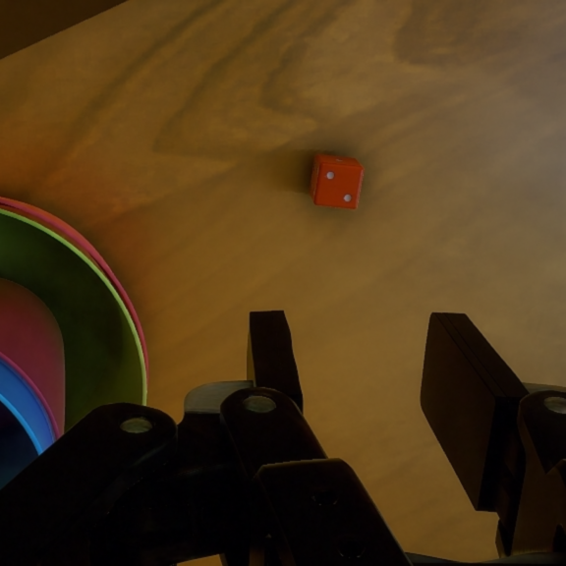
<question>For alignment with the surface at column 92, row 122, what lateral step should the arm take?
Options: 3 in to the right | 3 in to the left</question>
<answer>3 in to the left</answer>
<question>How far am I from the red die @ column 337, row 190, measured at the fingertips?
Options: 1 in | 5 in | 2 in</question>
<answer>5 in</answer>
<question>Please say distance from gripper finger tip until the surface at column 241, row 215.
Options: 6 in | 3 in | 9 in | 2 in</question>
<answer>6 in</answer>
